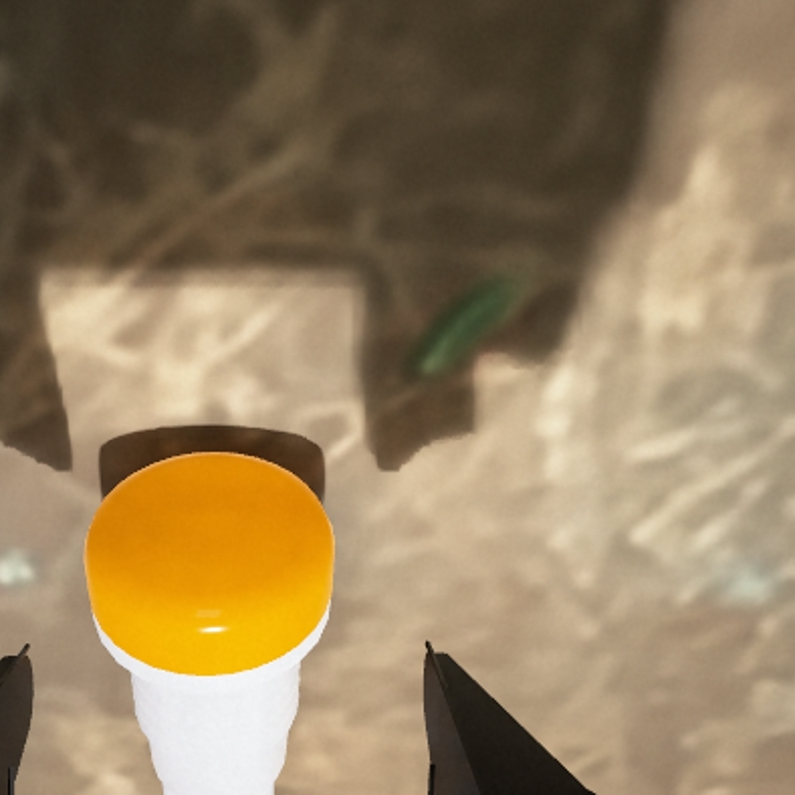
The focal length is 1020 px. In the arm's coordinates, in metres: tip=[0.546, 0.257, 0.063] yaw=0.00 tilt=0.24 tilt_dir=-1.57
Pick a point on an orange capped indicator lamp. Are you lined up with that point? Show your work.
Orange capped indicator lamp: pixel (178, 590)
Spot straight below the gripper: (225, 622)
Gap right in the picture ≈ -0.004 m
Gap up in the picture ≈ 0.002 m
Picture right, in the arm's axes = (cos(yaw), sin(yaw)) = (cos(0.00), sin(0.00)) = (1.000, 0.000)
Picture up, in the arm's axes = (-sin(yaw), cos(yaw)) = (0.000, 1.000)
Move = gap right × picture right + gap up × picture up = -0.004 × (1.000, 0.000) + 0.002 × (0.000, 1.000) = (-0.004, 0.002) m
Target = tip + move = (0.546, 0.257) + (-0.004, 0.002) = (0.542, 0.259) m
Length of the move = √((-0.004)² + 0.002²) = 0.004 m
Lined up (within 0.02 m)? 0.004 < 0.02, so yes
